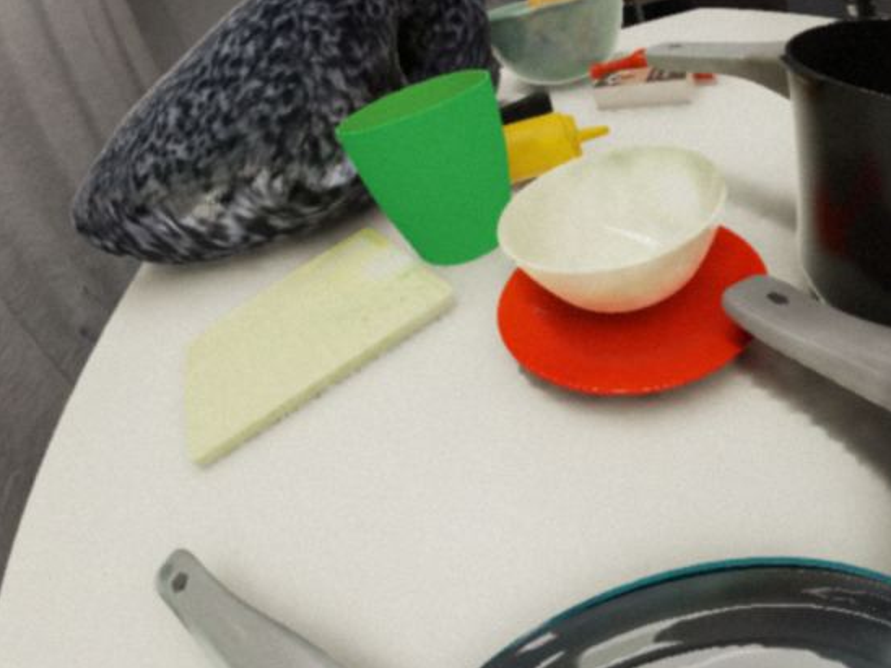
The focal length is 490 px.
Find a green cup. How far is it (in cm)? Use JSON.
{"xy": [456, 182], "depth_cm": 20.3}
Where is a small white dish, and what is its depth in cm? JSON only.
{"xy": [647, 215], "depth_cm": 18.7}
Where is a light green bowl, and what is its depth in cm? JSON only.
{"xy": [553, 51], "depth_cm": 40.8}
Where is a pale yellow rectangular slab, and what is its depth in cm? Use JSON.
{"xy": [231, 382], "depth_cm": 20.7}
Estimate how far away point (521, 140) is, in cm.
27.0
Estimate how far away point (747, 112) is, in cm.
28.0
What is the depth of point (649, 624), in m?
0.062
